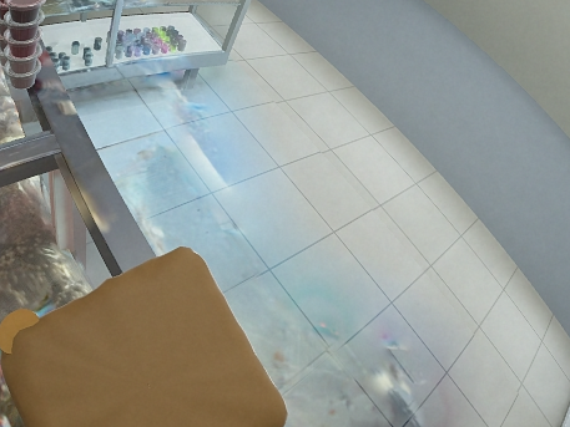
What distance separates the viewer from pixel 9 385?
15.8 cm

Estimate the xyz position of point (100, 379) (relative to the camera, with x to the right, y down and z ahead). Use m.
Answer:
(-0.089, 0.080, 0.175)

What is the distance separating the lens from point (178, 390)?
189 millimetres

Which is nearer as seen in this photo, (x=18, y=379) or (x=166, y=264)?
(x=18, y=379)

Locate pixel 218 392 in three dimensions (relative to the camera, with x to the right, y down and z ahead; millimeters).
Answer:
(-33, 92, 196)

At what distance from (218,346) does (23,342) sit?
10.3 centimetres

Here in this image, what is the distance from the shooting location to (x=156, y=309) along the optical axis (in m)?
0.208

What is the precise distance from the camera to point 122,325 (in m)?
0.195

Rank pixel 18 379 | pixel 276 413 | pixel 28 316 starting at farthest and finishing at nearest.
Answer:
pixel 276 413, pixel 28 316, pixel 18 379

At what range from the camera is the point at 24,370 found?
0.527 ft

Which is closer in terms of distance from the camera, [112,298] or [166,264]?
[112,298]

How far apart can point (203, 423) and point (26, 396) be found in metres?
0.088

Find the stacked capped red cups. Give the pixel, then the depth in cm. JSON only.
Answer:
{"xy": [15, 59], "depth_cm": 37.0}

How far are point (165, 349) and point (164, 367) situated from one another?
0.010 m

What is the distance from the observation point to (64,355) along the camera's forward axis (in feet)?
0.568

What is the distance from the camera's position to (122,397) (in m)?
0.174

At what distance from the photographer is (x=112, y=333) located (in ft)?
0.626
